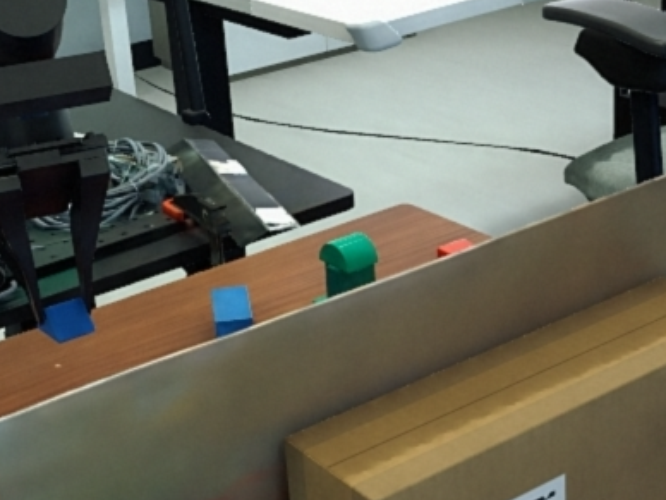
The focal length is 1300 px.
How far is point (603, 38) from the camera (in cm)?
153.0
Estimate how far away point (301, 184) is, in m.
1.375
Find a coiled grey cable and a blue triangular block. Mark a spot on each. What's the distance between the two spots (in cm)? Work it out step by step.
Coiled grey cable: at (115, 207), depth ≈ 131.0 cm
Blue triangular block: at (71, 318), depth ≈ 90.9 cm
Difference across the image ≈ 6.6 cm
Depth difference = 131.0 − 90.9 = 40.1 cm
Total distance = √(difference across the image² + depth difference²) = √(6.6² + 40.1²) = 40.6 cm
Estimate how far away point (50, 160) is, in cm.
85.6
